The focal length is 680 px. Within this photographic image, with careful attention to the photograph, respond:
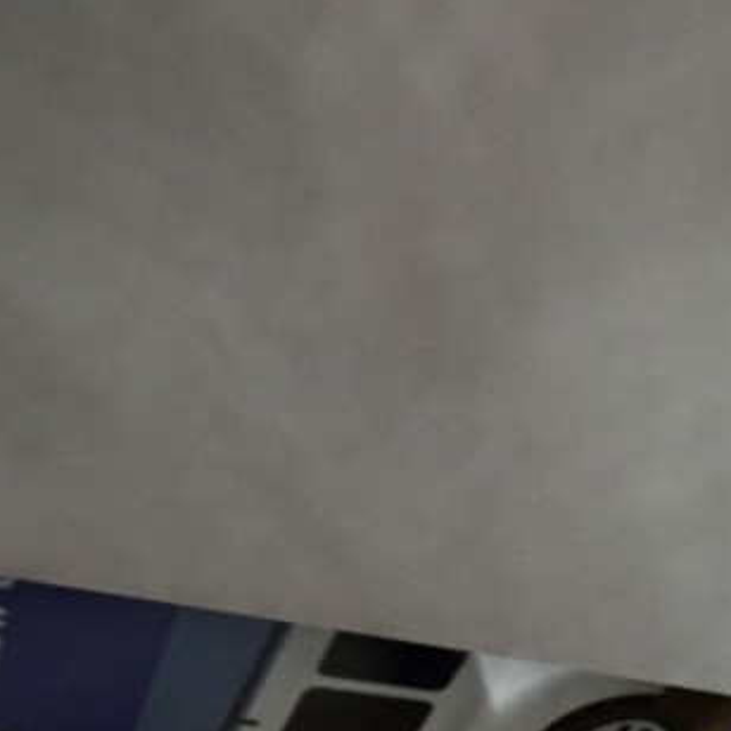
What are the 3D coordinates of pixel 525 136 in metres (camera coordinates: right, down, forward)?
(0.011, -0.016, 0.047)

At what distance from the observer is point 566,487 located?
0.216 ft

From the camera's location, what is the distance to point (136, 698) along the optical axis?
88 mm

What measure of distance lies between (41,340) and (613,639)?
0.229ft

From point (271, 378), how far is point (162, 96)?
23mm

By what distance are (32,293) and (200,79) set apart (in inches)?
0.81

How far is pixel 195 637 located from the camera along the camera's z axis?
0.084 meters

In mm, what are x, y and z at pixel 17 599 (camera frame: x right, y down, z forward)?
(-38, 26, 78)

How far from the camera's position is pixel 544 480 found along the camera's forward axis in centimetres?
6.5

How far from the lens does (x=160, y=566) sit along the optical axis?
69mm

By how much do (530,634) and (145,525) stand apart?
4.5cm

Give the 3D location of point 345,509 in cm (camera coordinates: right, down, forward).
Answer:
(-0.2, 1.4, 6.6)

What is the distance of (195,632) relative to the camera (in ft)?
0.273

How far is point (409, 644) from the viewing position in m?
0.088

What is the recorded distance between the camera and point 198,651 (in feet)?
0.278

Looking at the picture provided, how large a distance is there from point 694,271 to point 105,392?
4.9 cm

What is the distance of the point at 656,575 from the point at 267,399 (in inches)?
1.92

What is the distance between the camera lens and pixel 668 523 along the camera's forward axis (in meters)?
0.069
